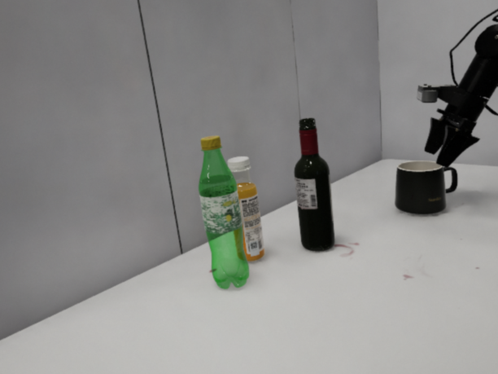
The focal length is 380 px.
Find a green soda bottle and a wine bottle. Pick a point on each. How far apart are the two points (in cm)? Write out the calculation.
Green soda bottle: at (223, 204), depth ~ 56.8 cm
Wine bottle: at (311, 179), depth ~ 64.8 cm
Offset in the image plane ~ 16.0 cm
Depth offset = 64.8 - 56.8 = 8.0 cm
Distance = sqrt(offset in the image plane**2 + depth offset**2) = sqrt(16.0**2 + 8.0**2) = 17.9 cm
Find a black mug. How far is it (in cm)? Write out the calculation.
Location: (413, 197)
Edges: (395, 187), (456, 187)
Size in the image = 456 - 395 = 61 px
Real size ~ 12.3 cm
Distance from the camera = focal length * real size / size in the image = 380 * 12.3 / 61 = 76.6 cm
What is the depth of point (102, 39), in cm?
62.7
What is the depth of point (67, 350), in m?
0.520
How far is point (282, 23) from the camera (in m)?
0.877
